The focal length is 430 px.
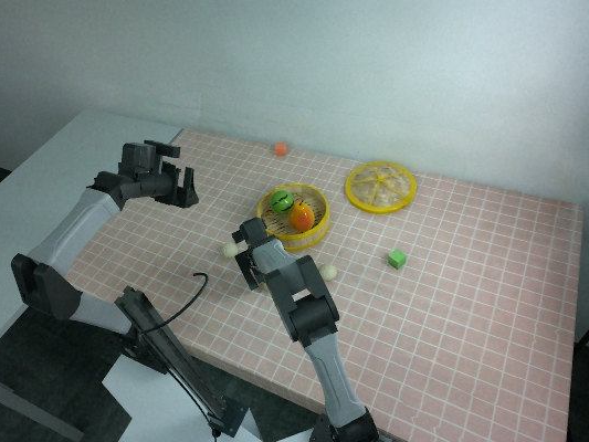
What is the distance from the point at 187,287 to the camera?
125.6 cm

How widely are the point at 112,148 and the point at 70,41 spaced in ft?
1.46

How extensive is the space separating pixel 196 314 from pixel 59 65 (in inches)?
53.54

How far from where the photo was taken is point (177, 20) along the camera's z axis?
54.82 inches

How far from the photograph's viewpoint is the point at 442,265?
1.20m

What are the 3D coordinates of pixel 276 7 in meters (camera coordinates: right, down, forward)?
(-0.050, -0.598, 1.212)

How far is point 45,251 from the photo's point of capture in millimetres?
789

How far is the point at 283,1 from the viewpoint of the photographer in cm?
119.1

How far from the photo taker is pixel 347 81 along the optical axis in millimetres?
1296

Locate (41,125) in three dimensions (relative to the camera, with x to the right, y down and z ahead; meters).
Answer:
(-1.379, -0.521, 2.317)

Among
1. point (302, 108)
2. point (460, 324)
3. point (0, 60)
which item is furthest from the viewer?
point (0, 60)

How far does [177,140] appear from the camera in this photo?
1.72 metres

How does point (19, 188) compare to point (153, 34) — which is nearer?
point (153, 34)

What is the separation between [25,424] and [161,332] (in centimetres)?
162.8

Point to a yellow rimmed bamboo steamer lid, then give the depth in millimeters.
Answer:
(388, 195), 1354 millimeters

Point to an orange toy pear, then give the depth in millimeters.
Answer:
(305,220), 1256 millimeters

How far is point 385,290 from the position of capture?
3.828 ft

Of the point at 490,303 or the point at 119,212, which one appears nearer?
the point at 490,303

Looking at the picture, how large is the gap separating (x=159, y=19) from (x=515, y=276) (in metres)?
1.33

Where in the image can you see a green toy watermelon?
(279, 198)
